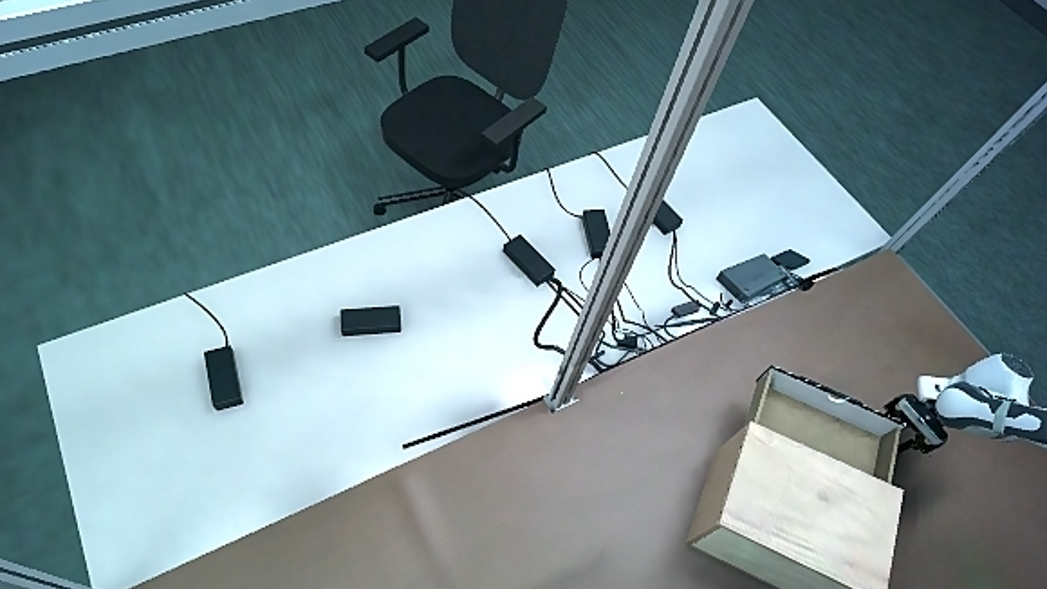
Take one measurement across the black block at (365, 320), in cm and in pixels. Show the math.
Actual size ≈ 15.6 cm
Edges: (341, 323), (400, 318)
Size in the image = √((400 − 341)² + (323 − 318)²) = 59 px
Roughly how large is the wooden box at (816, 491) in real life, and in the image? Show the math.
Actual size ≈ 47.0 cm
Edges: (772, 585), (860, 401)
Size in the image = √((860 − 772)² + (585 − 401)²) = 204 px
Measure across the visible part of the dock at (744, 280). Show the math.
Actual size ≈ 16.5 cm
Edges: (727, 289), (775, 265)
Size in the image = √((775 − 727)² + (289 − 265)²) = 54 px
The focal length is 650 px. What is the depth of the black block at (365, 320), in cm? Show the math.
Distance = focal length × actual size / size in the image = 650 × 15.6 / 59 = 171.9 cm
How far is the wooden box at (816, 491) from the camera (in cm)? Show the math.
Distance = focal length × actual size / size in the image = 650 × 47.0 / 204 = 149.8 cm
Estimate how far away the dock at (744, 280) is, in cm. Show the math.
Distance = focal length × actual size / size in the image = 650 × 16.5 / 54 = 198.6 cm
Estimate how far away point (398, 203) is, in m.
2.79
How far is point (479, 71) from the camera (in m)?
2.48
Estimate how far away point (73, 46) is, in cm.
42.0
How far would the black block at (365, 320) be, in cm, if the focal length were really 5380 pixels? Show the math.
Distance = focal length × actual size / size in the image = 5380 × 15.6 / 59 = 1422.5 cm
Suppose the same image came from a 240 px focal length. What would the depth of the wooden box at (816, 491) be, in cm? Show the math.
Distance = focal length × actual size / size in the image = 240 × 47.0 / 204 = 55.3 cm
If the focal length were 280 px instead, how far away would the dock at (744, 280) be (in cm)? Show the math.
Distance = focal length × actual size / size in the image = 280 × 16.5 / 54 = 85.6 cm
